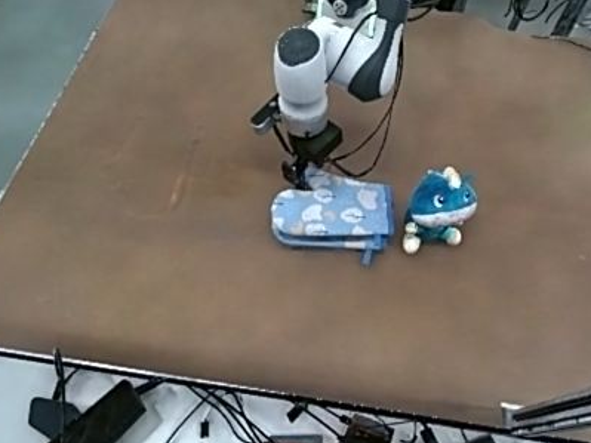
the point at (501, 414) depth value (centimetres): 83.5
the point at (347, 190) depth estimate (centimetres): 103.2
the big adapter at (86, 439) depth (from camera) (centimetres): 84.5
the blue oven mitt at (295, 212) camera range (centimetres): 100.9
